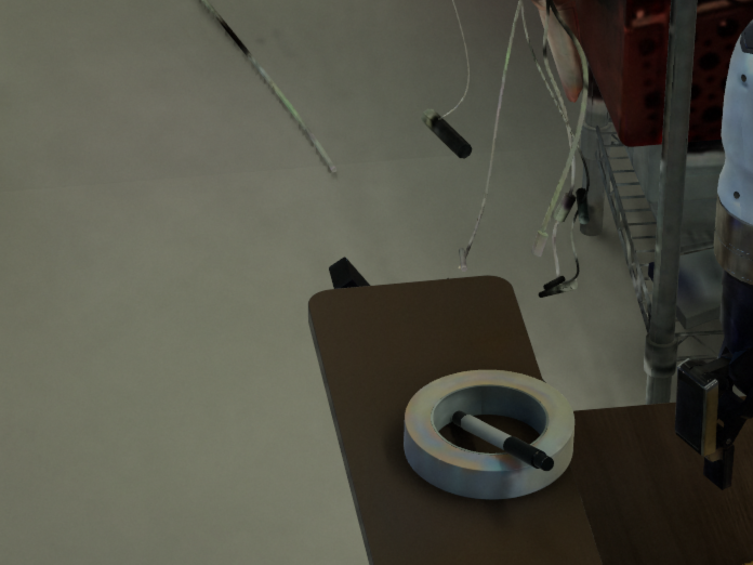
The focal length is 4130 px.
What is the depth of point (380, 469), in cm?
275.4
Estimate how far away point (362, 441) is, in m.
2.778
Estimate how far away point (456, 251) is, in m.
4.459
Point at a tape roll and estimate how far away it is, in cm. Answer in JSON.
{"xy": [466, 393], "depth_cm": 279.0}
